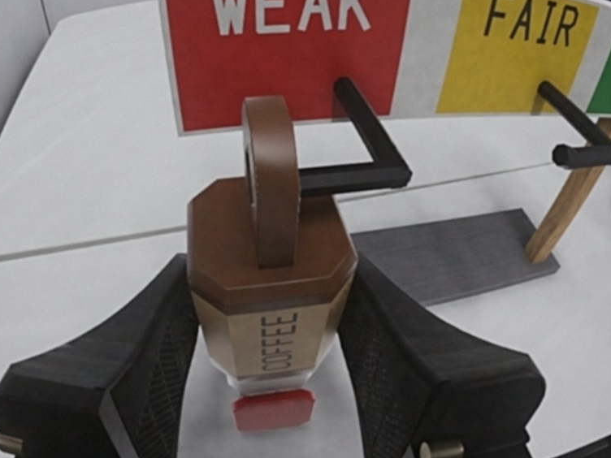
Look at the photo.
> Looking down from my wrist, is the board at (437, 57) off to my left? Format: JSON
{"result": false}
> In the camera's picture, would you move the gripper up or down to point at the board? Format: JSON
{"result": "up"}
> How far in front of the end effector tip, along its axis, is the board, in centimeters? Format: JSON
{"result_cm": 2.3}
